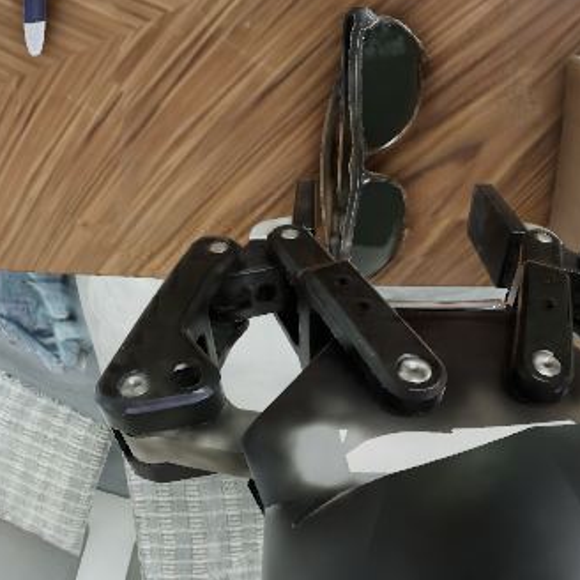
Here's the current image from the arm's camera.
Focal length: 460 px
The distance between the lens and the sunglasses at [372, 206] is 20.4 cm.
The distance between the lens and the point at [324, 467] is 6.7 cm.
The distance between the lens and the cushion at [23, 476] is 103.1 cm.
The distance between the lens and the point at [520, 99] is 18.8 cm.
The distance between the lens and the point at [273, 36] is 18.1 cm.
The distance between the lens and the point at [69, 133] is 21.2 cm.
